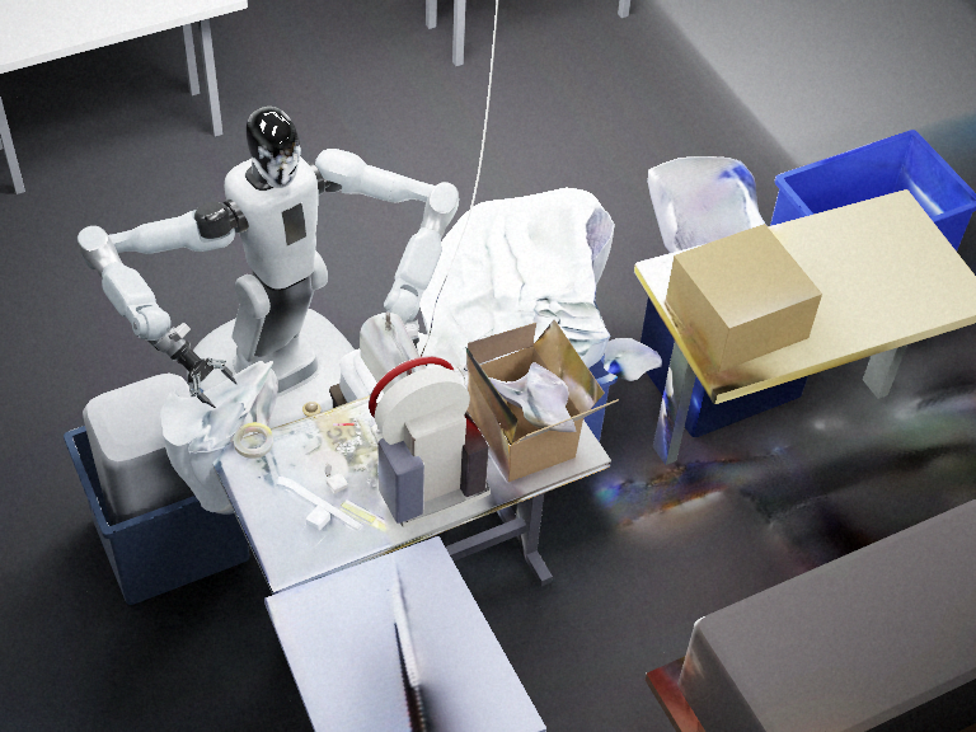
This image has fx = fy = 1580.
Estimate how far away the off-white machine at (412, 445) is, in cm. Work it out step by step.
Physical size: about 29.2 cm
Opposite edges: (377, 458), (476, 424)
Apparent size = sqrt((476 - 377)^2 + (458 - 424)^2) = 105 px
Depth = focal length * physical size / apparent size = 1580 * 29.2 / 105 = 439.4 cm
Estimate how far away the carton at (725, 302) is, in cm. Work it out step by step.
Physical size: about 41.5 cm
Opposite edges: (679, 320), (805, 272)
Apparent size = sqrt((805 - 679)^2 + (320 - 272)^2) = 135 px
Depth = focal length * physical size / apparent size = 1580 * 41.5 / 135 = 485.7 cm
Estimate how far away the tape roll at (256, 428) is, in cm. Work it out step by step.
Physical size: about 11.5 cm
Opposite edges: (233, 440), (273, 440)
Apparent size = 273 - 233 = 40 px
Depth = focal length * physical size / apparent size = 1580 * 11.5 / 40 = 454.2 cm
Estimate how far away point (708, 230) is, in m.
5.522
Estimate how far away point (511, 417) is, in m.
4.371
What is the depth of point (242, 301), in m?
4.959
